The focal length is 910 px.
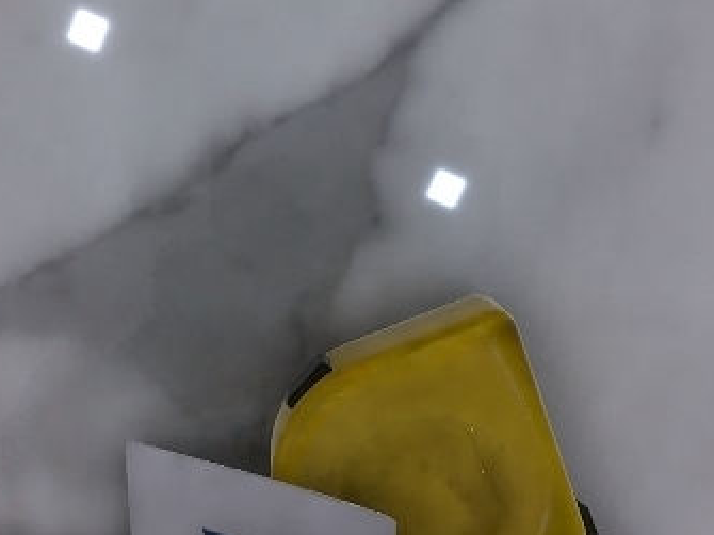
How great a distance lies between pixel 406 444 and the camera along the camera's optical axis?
153 millimetres

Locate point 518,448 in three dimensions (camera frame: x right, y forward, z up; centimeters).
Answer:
(2.7, 15.4, -3.0)

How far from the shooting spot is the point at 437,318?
159 millimetres

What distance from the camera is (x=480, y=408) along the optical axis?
0.153 metres

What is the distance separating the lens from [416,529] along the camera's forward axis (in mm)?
156

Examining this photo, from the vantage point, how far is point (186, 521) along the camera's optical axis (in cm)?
15.8

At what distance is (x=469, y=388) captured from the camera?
152 millimetres

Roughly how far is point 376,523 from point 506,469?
2.7cm

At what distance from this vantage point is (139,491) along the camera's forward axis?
0.164 m

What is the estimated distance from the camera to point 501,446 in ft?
0.506

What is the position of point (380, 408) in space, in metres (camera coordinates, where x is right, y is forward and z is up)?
(0.004, 0.151, -0.023)

